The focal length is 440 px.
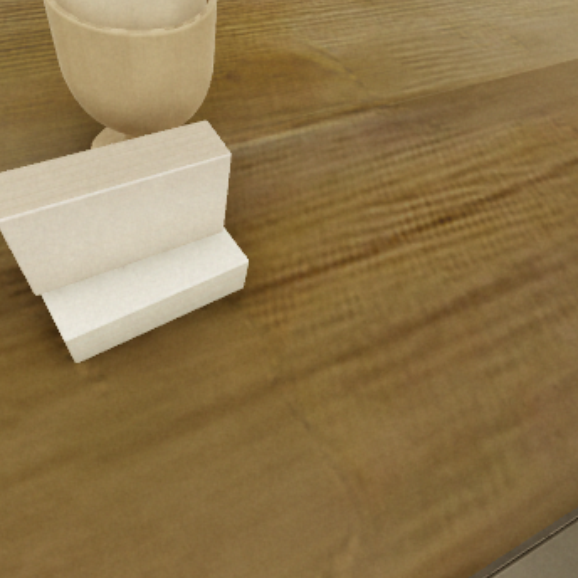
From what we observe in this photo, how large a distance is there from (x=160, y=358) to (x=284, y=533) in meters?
0.061

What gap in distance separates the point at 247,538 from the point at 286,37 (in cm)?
23.8

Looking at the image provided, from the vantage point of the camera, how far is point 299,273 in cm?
16.0

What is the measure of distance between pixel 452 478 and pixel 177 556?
0.081 meters

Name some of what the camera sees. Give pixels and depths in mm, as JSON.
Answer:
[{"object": "flat white block", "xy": [162, 283], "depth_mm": 128}, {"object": "wooden cup", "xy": [116, 94], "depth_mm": 128}, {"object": "wooden block", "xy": [140, 220], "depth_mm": 118}]

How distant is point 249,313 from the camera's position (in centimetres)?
14.6

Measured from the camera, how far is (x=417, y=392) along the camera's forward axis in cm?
14.2

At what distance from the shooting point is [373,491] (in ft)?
0.395

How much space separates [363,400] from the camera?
13.6 centimetres

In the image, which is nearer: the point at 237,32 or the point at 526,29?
the point at 237,32

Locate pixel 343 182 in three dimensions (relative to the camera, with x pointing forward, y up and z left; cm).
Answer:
(19.2, 4.1, -2.0)

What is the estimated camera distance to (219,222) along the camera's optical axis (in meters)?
0.138

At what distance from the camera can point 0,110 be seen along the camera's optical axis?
17.8 cm

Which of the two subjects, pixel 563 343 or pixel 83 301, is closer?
pixel 83 301

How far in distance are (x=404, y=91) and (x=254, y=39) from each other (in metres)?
0.080

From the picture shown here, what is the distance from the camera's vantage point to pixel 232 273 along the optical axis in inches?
5.45

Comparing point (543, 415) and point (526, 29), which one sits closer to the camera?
point (543, 415)

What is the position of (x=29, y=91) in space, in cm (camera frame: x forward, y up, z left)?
(18.7, 8.3, 11.2)
